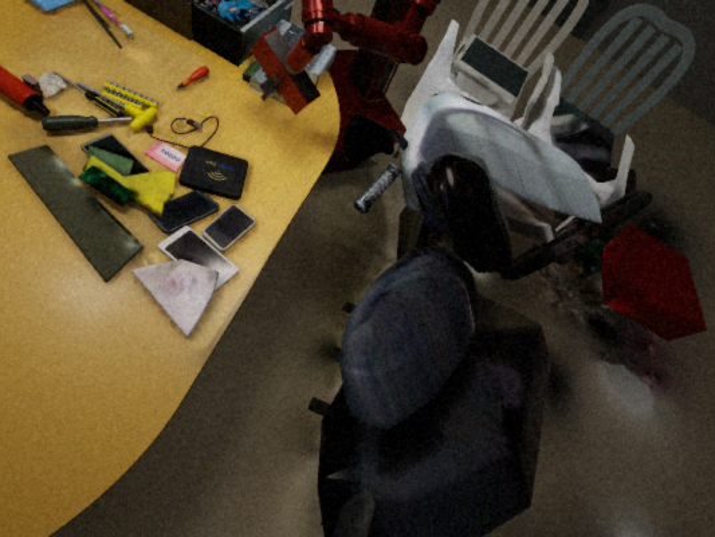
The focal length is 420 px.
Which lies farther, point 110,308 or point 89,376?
point 110,308

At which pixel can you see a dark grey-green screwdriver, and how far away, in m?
[57,121], 0.829 m

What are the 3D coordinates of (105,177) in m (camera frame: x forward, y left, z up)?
(0.815, 0.481, 0.173)

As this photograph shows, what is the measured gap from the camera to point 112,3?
3.475 ft

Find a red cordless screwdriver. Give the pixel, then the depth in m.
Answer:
(27, 90), 0.827 m

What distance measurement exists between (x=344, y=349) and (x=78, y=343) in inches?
18.19

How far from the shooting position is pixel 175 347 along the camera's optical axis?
738 millimetres

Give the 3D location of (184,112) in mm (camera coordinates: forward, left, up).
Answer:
(977, 396, 359)

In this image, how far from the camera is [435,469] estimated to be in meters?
0.978

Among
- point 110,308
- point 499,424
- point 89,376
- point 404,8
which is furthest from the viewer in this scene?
point 404,8

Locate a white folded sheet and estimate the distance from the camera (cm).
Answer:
[168,289], 76.1 cm

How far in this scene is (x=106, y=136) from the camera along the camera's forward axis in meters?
0.873

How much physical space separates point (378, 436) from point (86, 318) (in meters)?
0.663

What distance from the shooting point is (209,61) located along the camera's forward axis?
3.531ft

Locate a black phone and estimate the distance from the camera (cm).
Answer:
(196, 207), 86.3 cm

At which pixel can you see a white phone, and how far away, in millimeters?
(193, 251), 819 millimeters

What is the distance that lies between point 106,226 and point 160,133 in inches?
10.29

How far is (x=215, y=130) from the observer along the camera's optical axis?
0.975 metres

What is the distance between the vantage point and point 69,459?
62.1cm

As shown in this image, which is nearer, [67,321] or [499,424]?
[67,321]

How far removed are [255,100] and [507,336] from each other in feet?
3.235

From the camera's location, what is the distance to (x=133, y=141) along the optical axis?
898 millimetres
